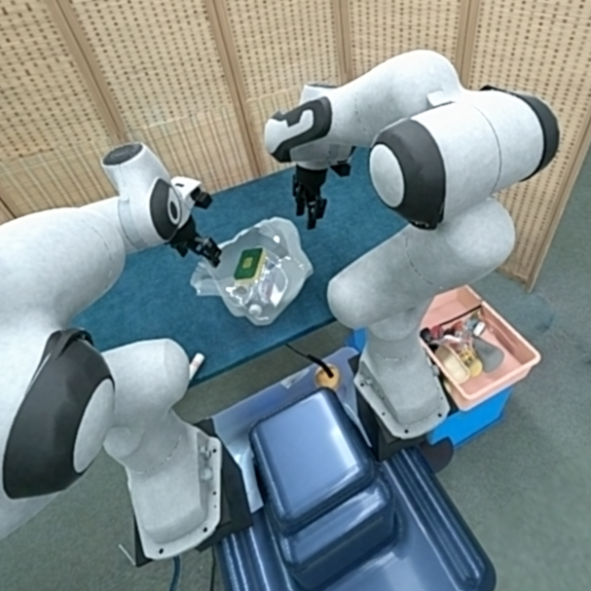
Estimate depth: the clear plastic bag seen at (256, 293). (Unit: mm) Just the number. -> 1020
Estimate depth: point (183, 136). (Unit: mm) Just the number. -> 1642
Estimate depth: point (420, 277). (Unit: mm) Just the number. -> 526
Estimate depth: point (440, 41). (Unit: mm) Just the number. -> 1363
